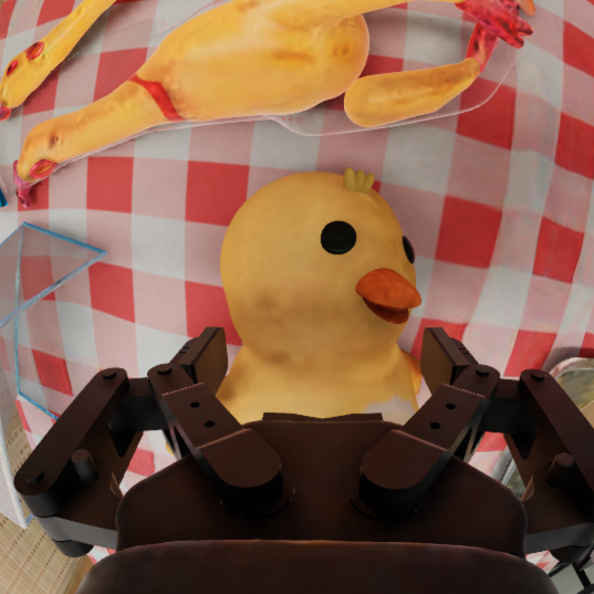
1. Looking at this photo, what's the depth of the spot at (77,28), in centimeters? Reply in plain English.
The distance between the lens and the spot at (77,28) is 14.6 centimeters.
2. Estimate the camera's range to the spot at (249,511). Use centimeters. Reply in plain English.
The z-distance from the camera to the spot at (249,511) is 5.5 centimeters.
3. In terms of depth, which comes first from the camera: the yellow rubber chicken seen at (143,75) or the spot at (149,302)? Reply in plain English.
Checking the yellow rubber chicken seen at (143,75) against the spot at (149,302), the one with less depth is the yellow rubber chicken seen at (143,75).
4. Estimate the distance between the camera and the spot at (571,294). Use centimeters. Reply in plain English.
The camera is separated from the spot at (571,294) by 21.0 centimeters.
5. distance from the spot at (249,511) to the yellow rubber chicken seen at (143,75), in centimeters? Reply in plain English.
The distance of the spot at (249,511) from the yellow rubber chicken seen at (143,75) is about 17.6 centimeters.
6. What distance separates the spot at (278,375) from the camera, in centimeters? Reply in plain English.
Seen from the camera, the spot at (278,375) lies at a depth of 14.5 centimeters.
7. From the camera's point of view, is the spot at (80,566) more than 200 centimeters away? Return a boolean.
False
